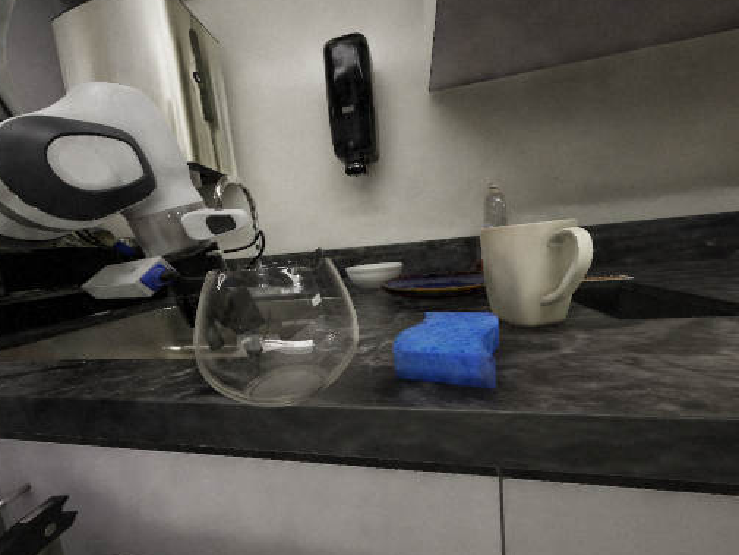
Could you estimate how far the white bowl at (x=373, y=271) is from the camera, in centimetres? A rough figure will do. 65 centimeters
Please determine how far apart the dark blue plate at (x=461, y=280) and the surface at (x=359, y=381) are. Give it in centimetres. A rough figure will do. 45 centimeters
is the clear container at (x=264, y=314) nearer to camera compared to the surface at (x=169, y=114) yes
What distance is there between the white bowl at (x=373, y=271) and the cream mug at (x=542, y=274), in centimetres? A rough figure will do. 38 centimeters
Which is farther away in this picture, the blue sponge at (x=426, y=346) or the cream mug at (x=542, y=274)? the cream mug
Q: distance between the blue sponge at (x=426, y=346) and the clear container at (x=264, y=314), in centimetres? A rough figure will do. 12 centimeters
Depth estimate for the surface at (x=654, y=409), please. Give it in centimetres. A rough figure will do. 17 centimeters
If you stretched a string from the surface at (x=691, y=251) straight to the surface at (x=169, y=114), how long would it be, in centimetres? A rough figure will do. 119 centimeters
